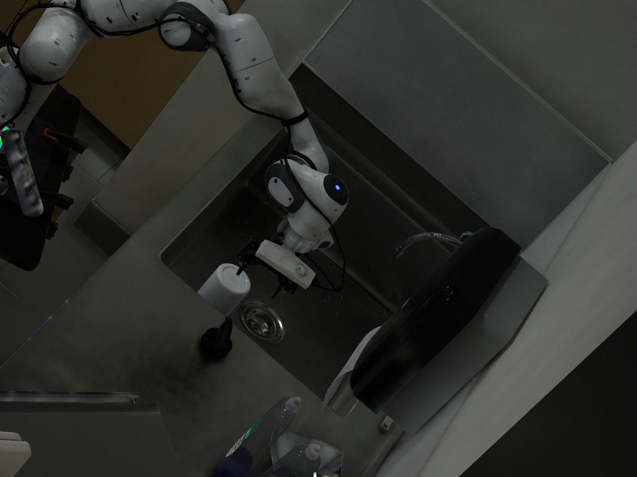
How wide does the hand have to open to take the black lid?
=> Just about 8 cm.
The black lid — depth?
=> The camera is 445 cm from the black lid.
Need the towel dispenser at (412, 378)'s length.
=> 45 cm end to end.
Give me the depth of the faucet.
=> Depth: 469 cm.
